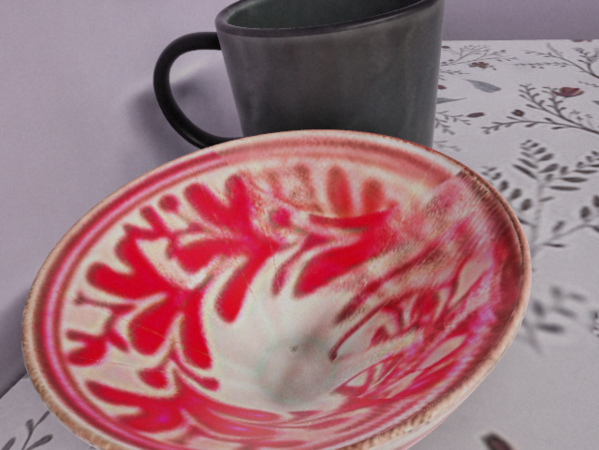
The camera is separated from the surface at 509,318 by 3 in.
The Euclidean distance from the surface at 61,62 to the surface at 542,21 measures 16 in.
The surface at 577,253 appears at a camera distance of 7 in.
